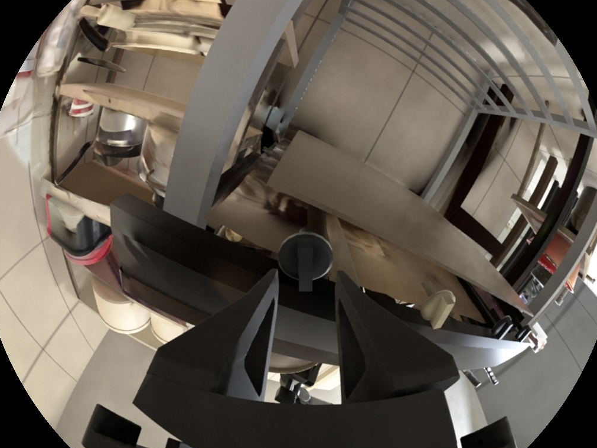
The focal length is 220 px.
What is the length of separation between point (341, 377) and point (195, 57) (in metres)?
0.898

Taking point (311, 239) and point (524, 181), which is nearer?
point (311, 239)

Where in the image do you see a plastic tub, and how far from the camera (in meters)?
(62, 217), 0.473 meters

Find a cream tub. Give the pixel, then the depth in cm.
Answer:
(129,314), 75.2 cm

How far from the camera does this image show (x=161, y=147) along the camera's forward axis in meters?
0.435

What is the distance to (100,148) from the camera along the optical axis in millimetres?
453

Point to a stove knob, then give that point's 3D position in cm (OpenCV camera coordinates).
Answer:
(309, 252), at (0.6, 1.5, 11.7)

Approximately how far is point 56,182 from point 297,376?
0.841 m

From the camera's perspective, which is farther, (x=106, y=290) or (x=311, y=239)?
(x=106, y=290)

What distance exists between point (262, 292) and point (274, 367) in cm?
30.4

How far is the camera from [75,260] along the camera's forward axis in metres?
0.592

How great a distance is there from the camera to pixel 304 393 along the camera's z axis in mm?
485

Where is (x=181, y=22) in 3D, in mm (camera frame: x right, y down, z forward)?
(-289, -496, 325)

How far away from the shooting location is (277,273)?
4.33 inches

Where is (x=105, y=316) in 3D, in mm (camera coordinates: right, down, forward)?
(-942, 450, 712)

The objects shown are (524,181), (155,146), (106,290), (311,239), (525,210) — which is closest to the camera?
(311,239)

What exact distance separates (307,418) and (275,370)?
1.112 ft

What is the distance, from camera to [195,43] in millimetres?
366

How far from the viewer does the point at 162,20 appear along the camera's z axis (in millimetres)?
312

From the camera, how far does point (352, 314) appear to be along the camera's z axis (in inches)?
2.86
